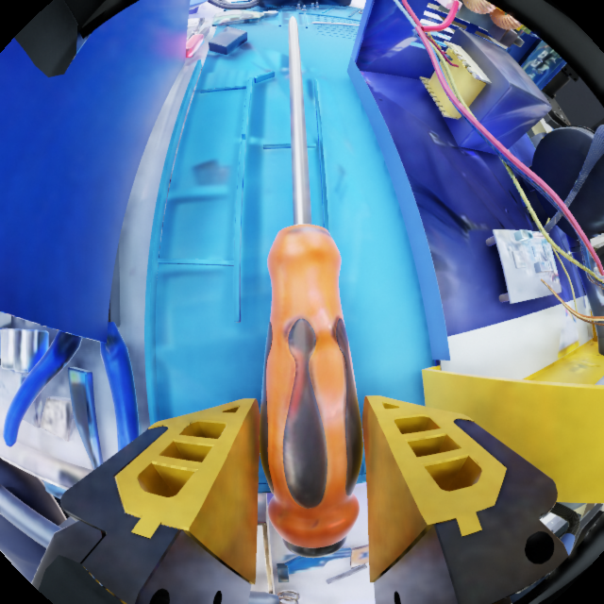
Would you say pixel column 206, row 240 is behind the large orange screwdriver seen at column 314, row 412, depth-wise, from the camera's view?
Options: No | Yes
Yes
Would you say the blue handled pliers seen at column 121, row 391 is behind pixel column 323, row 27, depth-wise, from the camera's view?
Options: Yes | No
No
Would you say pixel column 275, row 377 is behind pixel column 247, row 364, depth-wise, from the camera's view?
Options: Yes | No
No
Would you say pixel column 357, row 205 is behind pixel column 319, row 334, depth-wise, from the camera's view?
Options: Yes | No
Yes
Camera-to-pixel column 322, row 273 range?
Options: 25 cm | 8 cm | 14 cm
8 cm
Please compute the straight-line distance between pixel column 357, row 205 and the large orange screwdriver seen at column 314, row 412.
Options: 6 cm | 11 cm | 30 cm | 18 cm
11 cm
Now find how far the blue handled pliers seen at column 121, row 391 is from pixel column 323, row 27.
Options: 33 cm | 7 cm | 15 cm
33 cm
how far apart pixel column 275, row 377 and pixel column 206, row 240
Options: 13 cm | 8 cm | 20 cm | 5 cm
8 cm
